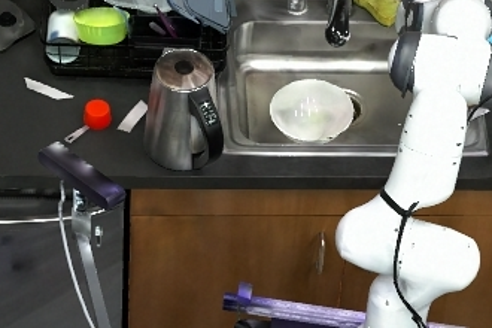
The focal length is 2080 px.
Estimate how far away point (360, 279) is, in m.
4.465
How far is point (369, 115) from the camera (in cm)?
451.0
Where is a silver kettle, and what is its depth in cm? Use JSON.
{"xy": [179, 117], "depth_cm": 408.8}
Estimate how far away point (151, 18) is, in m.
4.285
